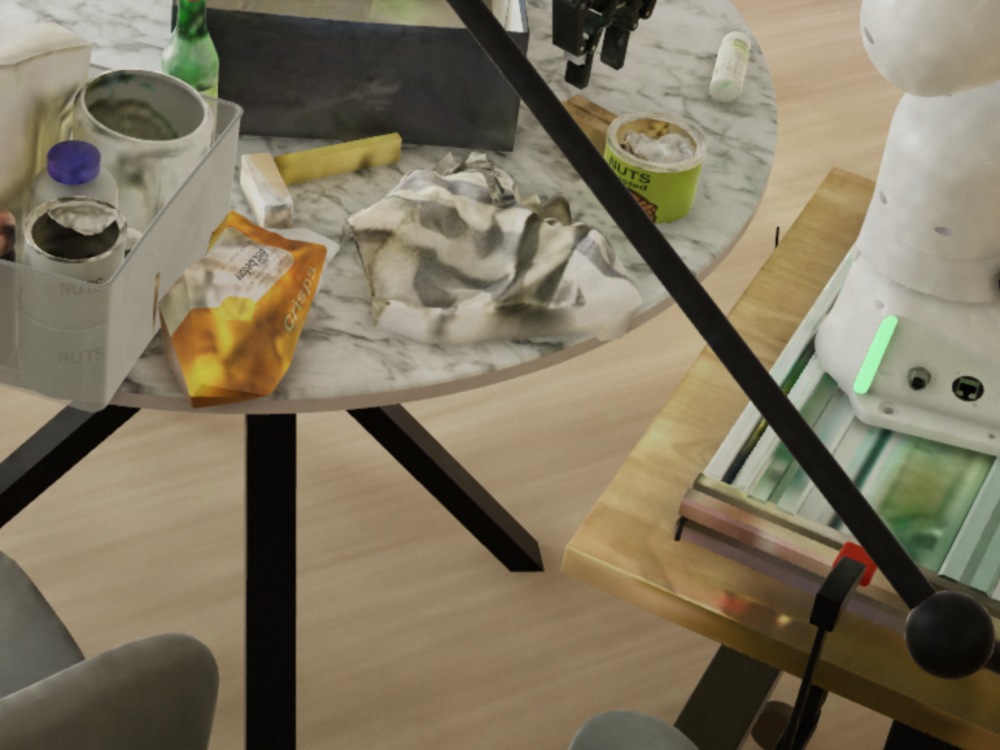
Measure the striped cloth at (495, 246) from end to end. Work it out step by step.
Physical size ~ 19.9 cm
Endpoints: (358, 249), (609, 244)
Size in pixels = sqrt((609 - 358)**2 + (249 - 244)**2) = 251 px
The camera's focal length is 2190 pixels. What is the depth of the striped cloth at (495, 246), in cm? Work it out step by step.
Depth = focal length * physical size / size in pixels = 2190 * 19.9 / 251 = 173.6 cm
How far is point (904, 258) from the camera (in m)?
1.626
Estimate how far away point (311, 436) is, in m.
2.748
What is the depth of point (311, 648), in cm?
246.4
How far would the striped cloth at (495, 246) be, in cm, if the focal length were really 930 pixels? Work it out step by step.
Depth = focal length * physical size / size in pixels = 930 * 19.9 / 251 = 73.7 cm
